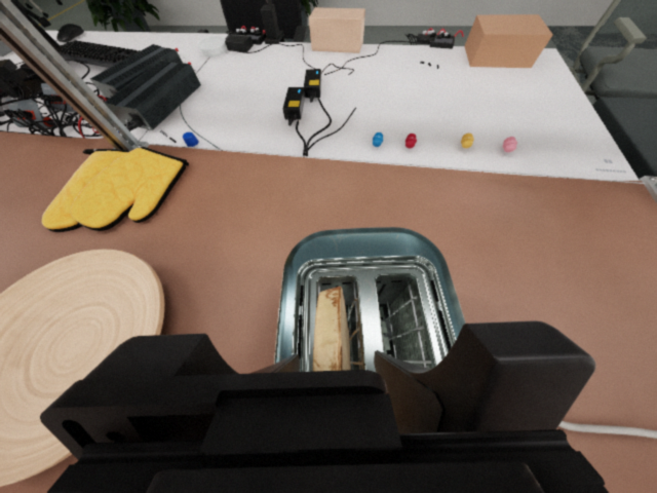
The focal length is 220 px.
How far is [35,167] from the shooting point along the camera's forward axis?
0.555m

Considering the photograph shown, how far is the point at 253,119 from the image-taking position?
2.051ft

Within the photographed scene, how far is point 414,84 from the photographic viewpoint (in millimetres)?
669

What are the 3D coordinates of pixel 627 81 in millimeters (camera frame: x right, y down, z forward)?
(1454, -801, 1063)

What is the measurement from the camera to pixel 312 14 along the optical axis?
73.0 centimetres

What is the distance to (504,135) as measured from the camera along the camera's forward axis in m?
0.547

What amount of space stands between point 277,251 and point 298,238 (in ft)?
0.149

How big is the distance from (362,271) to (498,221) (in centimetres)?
37.5

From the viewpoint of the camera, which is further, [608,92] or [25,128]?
[608,92]

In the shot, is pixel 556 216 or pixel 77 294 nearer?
pixel 77 294

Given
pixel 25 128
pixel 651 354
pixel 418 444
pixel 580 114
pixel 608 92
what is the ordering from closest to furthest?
pixel 418 444
pixel 651 354
pixel 580 114
pixel 25 128
pixel 608 92

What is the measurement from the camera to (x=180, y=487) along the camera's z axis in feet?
0.089

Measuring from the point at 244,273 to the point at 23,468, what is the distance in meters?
0.319

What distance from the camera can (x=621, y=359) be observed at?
0.307 m

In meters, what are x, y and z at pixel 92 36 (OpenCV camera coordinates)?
(-1.036, -0.923, 0.961)

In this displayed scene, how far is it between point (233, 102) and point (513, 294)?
850 mm

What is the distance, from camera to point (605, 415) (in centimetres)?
28.0
